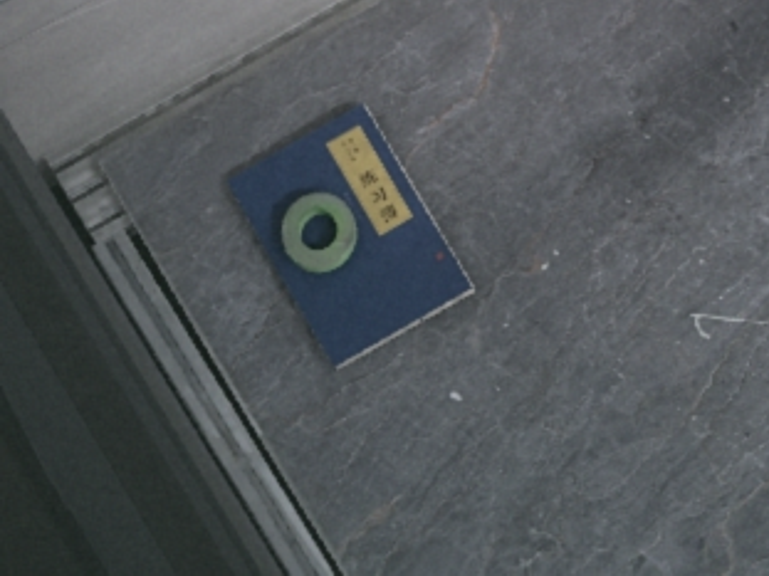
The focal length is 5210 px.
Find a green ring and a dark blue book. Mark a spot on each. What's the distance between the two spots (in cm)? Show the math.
Green ring: at (322, 260), depth ≈ 422.8 cm
Dark blue book: at (337, 302), depth ≈ 423.2 cm
Offset across the image ≈ 3.6 cm
Depth offset = 423.2 - 422.8 = 0.4 cm
Distance = √(offset across the image² + depth offset²) = √(3.6² + 0.4²) = 3.6 cm
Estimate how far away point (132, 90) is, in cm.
429.9
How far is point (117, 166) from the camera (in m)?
4.287
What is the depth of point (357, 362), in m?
4.226
